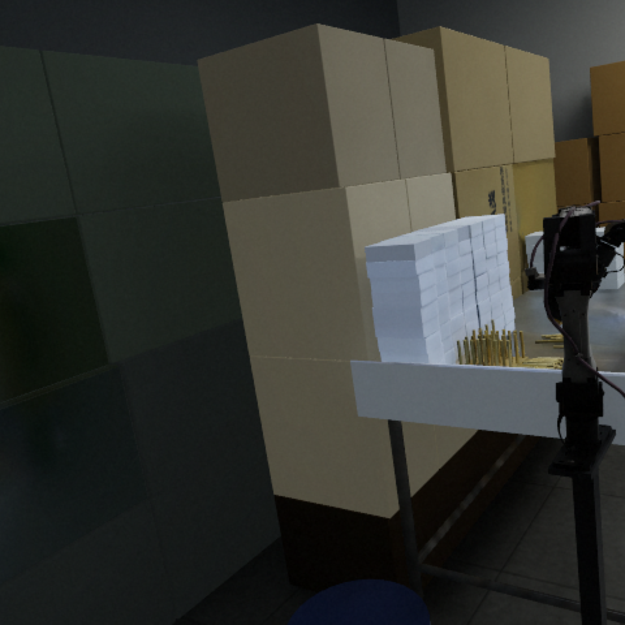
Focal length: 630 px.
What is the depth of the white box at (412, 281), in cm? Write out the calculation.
Physical size ≈ 17.2 cm
Opposite edges: (371, 287), (436, 279)
Size in pixels = sqrt((436 - 371)^2 + (287 - 279)^2) = 65 px
Distance from the camera = focal length * physical size / size in pixels = 630 * 17.2 / 65 = 166.7 cm
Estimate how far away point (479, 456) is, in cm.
244.3
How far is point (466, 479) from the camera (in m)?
2.342
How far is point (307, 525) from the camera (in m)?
2.061
